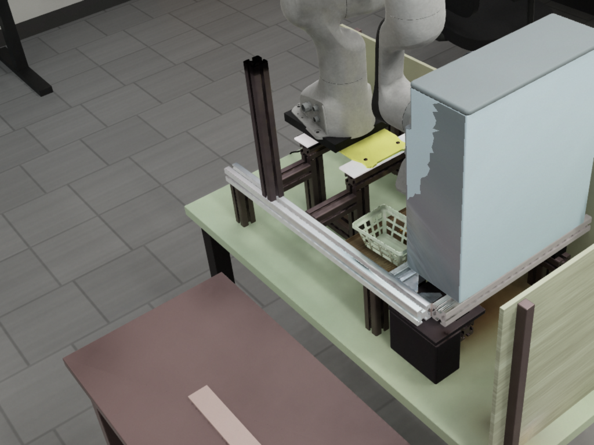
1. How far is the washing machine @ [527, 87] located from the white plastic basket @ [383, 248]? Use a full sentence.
The segment joining the washing machine @ [527, 87] and the white plastic basket @ [383, 248] has a length of 0.50 metres.
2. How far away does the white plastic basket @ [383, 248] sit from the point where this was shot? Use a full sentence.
From where the picture was taken, the white plastic basket @ [383, 248] is about 1.82 metres away.
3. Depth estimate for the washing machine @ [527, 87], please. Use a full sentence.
The range from the camera to the washing machine @ [527, 87] is 1.47 metres.
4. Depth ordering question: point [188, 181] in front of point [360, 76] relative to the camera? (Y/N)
N
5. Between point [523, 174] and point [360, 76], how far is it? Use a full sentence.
The segment joining point [360, 76] and point [523, 174] has a length of 0.51 metres.
